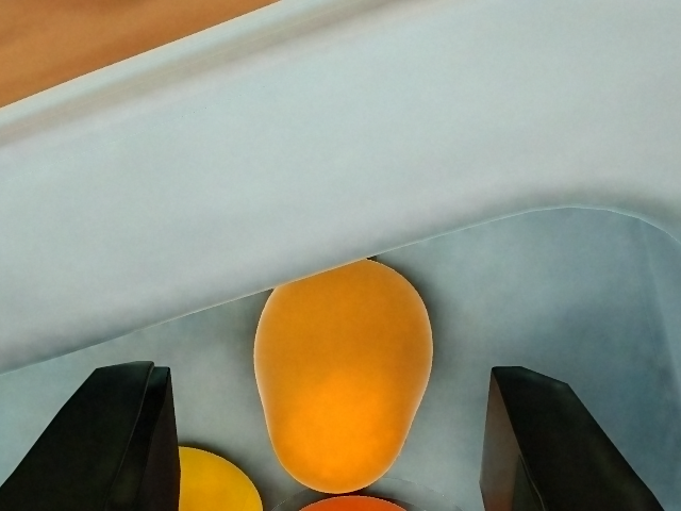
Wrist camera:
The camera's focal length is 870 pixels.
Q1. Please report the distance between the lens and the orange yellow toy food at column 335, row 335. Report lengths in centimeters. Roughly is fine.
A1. 14 cm

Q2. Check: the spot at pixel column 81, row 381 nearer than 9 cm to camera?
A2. No

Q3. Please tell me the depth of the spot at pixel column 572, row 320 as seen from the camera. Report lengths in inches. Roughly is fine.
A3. 6 in

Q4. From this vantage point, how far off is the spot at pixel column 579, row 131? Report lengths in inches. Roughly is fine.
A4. 4 in

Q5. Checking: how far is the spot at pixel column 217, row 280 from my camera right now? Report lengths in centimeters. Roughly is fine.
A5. 10 cm

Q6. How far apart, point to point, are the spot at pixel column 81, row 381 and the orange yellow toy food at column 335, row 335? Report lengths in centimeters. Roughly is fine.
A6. 6 cm

